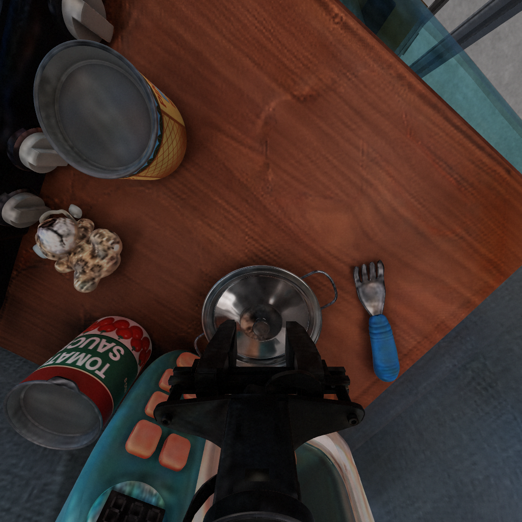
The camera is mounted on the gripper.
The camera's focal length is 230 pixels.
**Question:** The spot at pixel (x=240, y=227): still ahead of the fingertips after they advance 4 centimetres in the direction they face?
**Answer:** Yep.

**Question:** By how much should the gripper move forward to bring its tips level with the spot at pixel (x=234, y=201)? Tell me briefly.
**Answer:** 5 centimetres.

**Question:** For alignment with the spot at pixel (x=234, y=201), is a rightward move of the end effector required?
**Answer:** Nope.

**Question:** From the camera, how far is the spot at pixel (x=191, y=95)? Tell me briefly.
**Answer:** Estimated at 17 centimetres.

**Question:** Which of these is nearer to the robot's fingertips: the fork at (x=385, y=344) or the stove knob at (x=24, y=206)? Tell me briefly.
**Answer:** Looks like the fork.

**Question:** Tell me if the tool tip is pointed at the spot at pixel (x=240, y=227) with no more than 3.2 centimetres of miss.
**Answer:** Nope.

